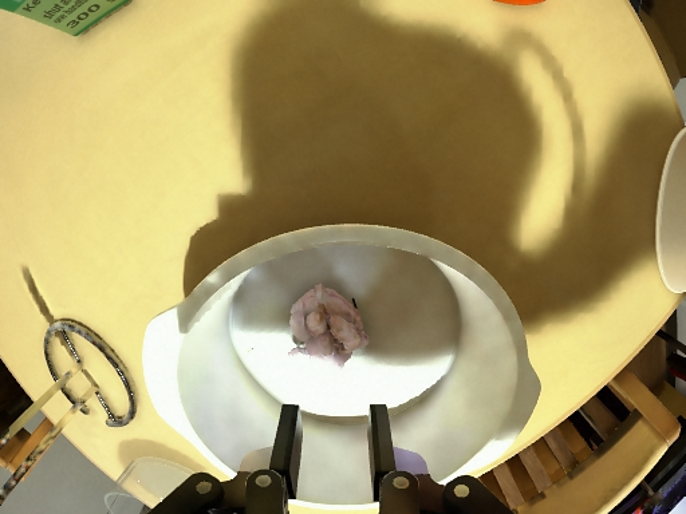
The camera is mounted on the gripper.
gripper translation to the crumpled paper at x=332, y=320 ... 0 cm to the left, then 1 cm up, then 7 cm forward.
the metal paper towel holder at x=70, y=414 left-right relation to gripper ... Left.
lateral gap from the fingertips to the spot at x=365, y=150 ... 2 cm to the right.
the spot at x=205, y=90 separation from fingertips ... 22 cm.
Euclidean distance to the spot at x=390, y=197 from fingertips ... 14 cm.
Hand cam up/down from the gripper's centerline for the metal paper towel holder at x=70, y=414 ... Down.
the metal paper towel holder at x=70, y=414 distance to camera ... 20 cm.
